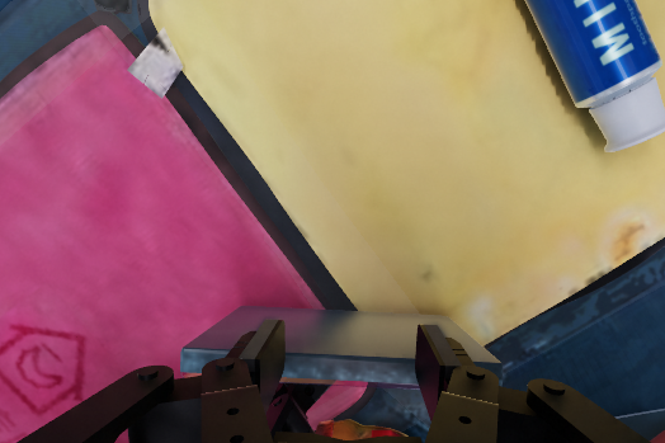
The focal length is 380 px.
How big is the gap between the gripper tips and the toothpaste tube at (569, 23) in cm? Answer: 17.7 centimetres
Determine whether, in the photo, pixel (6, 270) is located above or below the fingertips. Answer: above
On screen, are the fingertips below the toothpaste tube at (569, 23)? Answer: yes
